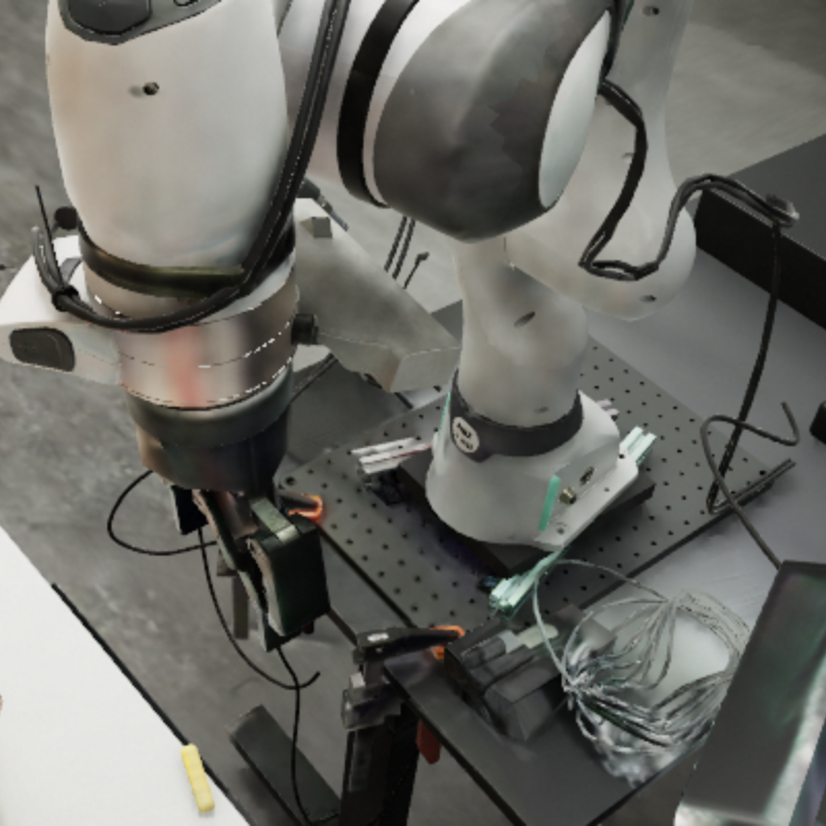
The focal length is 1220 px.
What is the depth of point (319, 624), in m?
2.105
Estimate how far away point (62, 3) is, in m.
0.414
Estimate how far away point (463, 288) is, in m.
1.048
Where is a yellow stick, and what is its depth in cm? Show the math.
Location: (195, 779)
Edges: (186, 745), (208, 811)
Apparent size = √((208 − 186)² + (811 − 745)²) = 70 px
Physical size ≈ 5.4 cm
Depth = focal length × physical size ÷ apparent size = 1220 × 5.4 ÷ 70 = 94.1 cm
